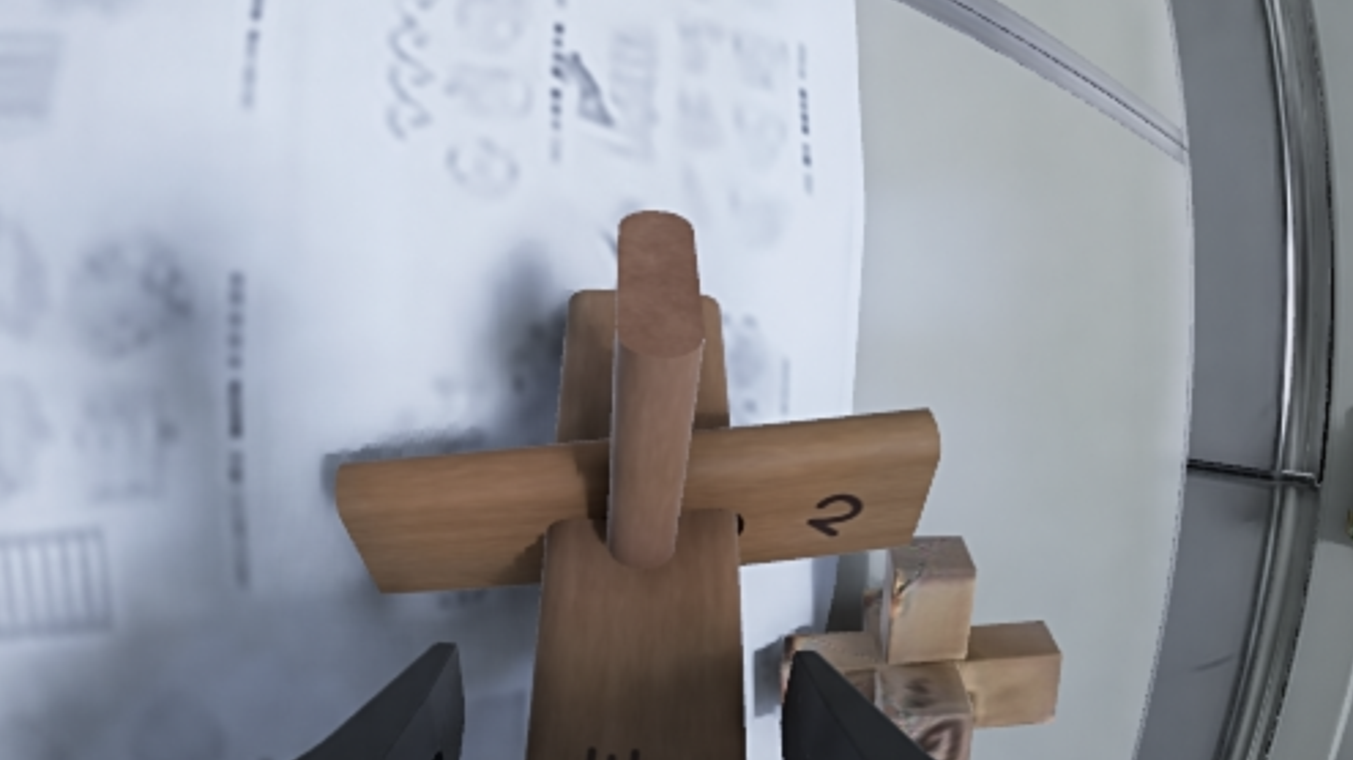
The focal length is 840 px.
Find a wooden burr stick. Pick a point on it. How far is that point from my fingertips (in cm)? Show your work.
Where the fingertips would meet: at (624, 683), depth ~ 11.0 cm
Wooden burr stick: at (654, 416), depth ~ 9.3 cm
Forward = object depth - fingertip depth = 9.3 - 11.0 = -1.7 cm
Right of the fingertips ~ 0.2 cm
Down from the fingertips ~ -3.6 cm
Total distance = sqrt(forward**2 + right**2 + down**2) = sqrt((-1.7)**2 + 0.2**2 + (-3.6)**2) = 4.0 cm
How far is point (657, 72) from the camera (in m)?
0.165
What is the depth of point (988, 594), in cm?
26.1
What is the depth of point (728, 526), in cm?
12.0
